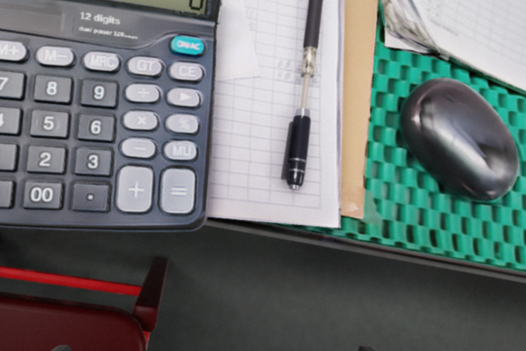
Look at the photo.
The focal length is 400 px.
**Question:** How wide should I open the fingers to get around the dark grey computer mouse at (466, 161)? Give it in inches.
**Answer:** Roughly 2.5 inches.

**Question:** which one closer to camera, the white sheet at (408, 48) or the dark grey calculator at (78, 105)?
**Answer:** The dark grey calculator sits closer.

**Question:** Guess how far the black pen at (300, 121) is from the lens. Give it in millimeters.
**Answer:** The depth is 243 millimeters.

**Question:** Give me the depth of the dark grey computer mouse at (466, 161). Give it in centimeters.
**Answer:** 26.8 centimeters or so.

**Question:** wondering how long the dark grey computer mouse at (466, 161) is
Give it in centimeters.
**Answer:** close to 9.3 centimeters

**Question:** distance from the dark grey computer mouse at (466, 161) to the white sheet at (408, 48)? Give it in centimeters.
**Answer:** 9.4 centimeters or so.

